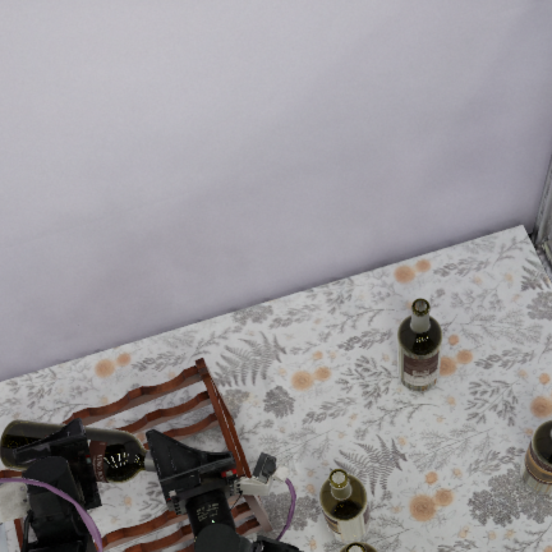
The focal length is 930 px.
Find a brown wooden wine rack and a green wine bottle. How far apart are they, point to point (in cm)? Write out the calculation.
Brown wooden wine rack: pixel (170, 386), depth ≈ 150.9 cm
Green wine bottle: pixel (415, 330), depth ≈ 150.0 cm
Gap across the image ≈ 40.9 cm
Depth gap = 150.9 − 150.0 = 0.9 cm
Distance = √(gap across the image² + depth gap²) = √(40.9² + 0.9²) = 40.9 cm
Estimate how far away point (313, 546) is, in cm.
159.2
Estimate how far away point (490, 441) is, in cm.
162.5
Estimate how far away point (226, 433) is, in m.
1.448
